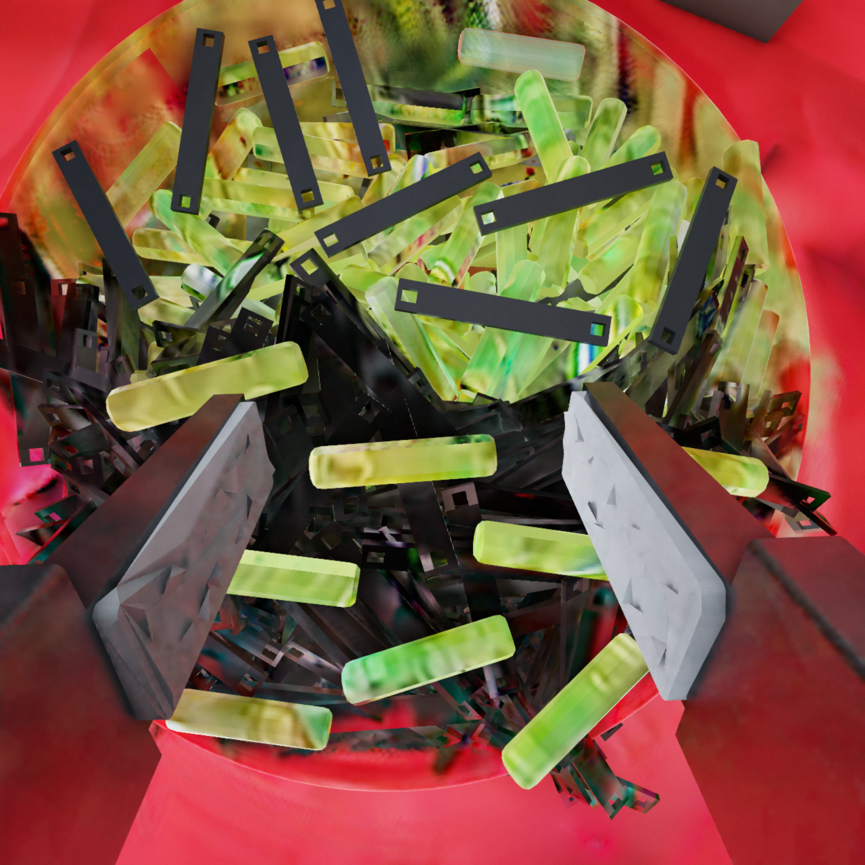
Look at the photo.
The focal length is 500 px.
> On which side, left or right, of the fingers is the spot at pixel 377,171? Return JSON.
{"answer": "left"}
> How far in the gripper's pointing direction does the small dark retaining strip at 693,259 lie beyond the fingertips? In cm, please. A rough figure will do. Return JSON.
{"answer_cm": 6}
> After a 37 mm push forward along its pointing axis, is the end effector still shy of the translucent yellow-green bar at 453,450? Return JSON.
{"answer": false}
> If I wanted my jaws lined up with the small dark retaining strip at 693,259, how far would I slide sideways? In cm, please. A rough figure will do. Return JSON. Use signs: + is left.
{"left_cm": -7}
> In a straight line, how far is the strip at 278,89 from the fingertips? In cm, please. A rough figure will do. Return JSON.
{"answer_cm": 13}
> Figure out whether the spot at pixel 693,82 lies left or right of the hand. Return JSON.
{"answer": "right"}
